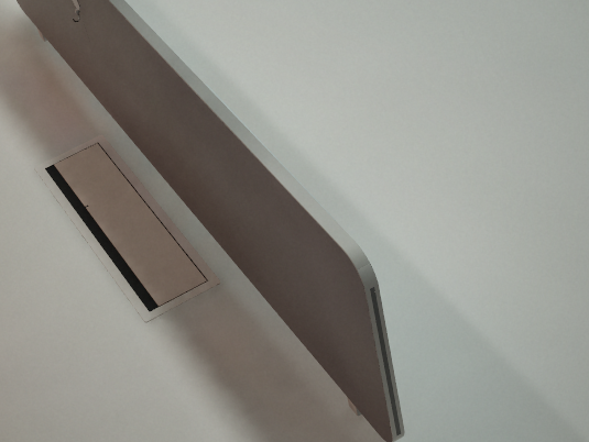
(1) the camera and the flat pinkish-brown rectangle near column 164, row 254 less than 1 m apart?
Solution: no
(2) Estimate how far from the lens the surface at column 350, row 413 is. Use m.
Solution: The camera sees the surface at column 350, row 413 at a depth of 1.77 m.
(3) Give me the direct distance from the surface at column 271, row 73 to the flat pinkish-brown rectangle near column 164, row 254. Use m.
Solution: The Euclidean distance from the surface at column 271, row 73 to the flat pinkish-brown rectangle near column 164, row 254 measures 0.41 m.
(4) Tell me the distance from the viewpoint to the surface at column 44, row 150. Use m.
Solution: The range from the camera to the surface at column 44, row 150 is 2.23 m.
